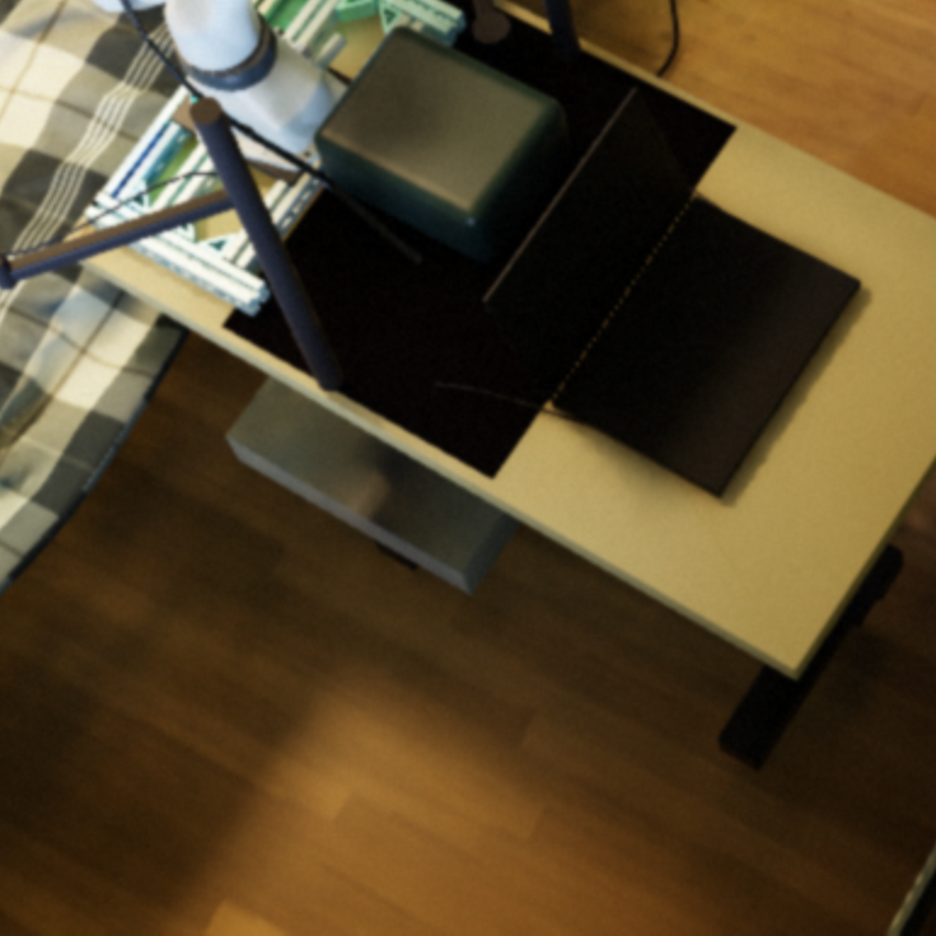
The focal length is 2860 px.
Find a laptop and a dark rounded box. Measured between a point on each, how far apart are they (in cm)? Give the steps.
Laptop: pixel (732, 351), depth ~ 358.2 cm
Dark rounded box: pixel (460, 176), depth ~ 361.3 cm
Difference across the image ~ 40.8 cm
Depth difference = 361.3 - 358.2 = 3.1 cm
Distance = sqrt(difference across the image**2 + depth difference**2) = sqrt(40.8**2 + 3.1**2) = 40.9 cm
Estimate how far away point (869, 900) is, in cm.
402.2
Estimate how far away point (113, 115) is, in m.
3.98
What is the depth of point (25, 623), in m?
4.37
